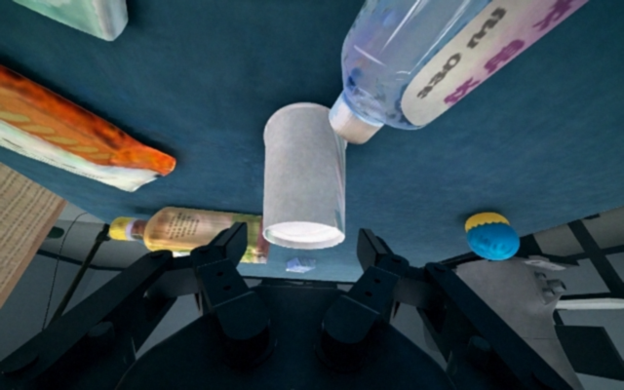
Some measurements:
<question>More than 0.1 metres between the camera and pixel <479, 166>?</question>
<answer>yes</answer>
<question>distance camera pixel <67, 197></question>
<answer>27.1 centimetres</answer>
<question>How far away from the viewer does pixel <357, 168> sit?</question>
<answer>20.2 centimetres</answer>
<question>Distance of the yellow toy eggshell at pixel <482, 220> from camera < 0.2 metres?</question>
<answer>no</answer>
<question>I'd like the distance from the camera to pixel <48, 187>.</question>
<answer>25.1 centimetres</answer>
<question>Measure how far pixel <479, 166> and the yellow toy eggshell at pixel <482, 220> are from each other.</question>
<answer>10.9 centimetres</answer>
